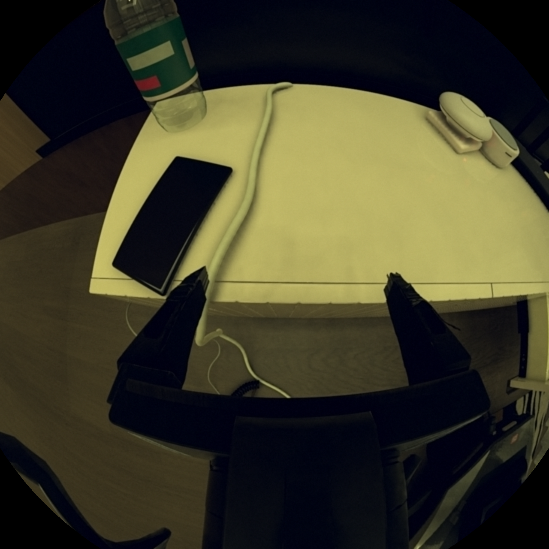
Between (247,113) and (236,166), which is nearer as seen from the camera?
(236,166)

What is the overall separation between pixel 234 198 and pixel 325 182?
0.288ft

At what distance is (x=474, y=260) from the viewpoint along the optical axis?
0.572 feet

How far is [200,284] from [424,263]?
0.19 m

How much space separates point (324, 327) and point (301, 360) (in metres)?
0.11

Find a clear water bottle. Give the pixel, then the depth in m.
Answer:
[154,55], 0.113 m

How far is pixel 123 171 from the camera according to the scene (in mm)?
218

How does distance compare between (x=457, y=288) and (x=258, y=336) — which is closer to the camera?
(x=457, y=288)

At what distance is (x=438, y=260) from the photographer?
17.6 centimetres

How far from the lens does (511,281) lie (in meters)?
0.17

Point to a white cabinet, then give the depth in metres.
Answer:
(250,301), 0.175 metres

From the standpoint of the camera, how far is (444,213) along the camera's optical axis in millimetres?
188

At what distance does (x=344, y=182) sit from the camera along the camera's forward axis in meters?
0.20

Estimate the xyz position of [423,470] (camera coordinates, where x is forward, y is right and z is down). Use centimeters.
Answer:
(43.3, 51.7, 67.8)

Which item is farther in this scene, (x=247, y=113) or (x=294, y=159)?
(x=247, y=113)

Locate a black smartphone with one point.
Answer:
(157, 251)

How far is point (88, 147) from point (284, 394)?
846 millimetres

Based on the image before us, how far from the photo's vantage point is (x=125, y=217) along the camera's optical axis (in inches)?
7.90

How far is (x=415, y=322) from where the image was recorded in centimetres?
7.9

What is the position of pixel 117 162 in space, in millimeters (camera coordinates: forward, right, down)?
(461, -438, -311)
